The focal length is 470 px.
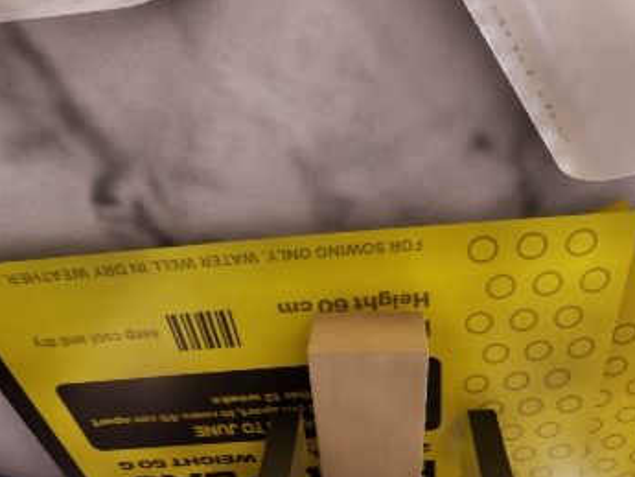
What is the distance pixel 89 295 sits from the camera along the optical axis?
0.369 feet

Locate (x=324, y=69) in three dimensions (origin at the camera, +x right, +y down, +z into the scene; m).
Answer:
(0.003, -0.029, 0.091)

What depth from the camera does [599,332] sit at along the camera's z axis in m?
0.103

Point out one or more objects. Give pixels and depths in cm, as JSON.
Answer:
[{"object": "flat yellow rectangle", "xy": [615, 465], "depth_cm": 12.5}, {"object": "wooden block", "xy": [357, 476], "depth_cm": 11.2}]

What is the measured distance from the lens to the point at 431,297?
0.104m

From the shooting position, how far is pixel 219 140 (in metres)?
0.099

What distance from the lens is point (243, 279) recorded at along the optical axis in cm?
10.7

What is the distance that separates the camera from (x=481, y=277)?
100 mm

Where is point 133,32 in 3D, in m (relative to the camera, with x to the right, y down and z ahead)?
(-0.030, -0.034, 0.093)

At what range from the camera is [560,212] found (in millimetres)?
97

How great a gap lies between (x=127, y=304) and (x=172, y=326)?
0.035ft

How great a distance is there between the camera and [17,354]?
0.122 meters
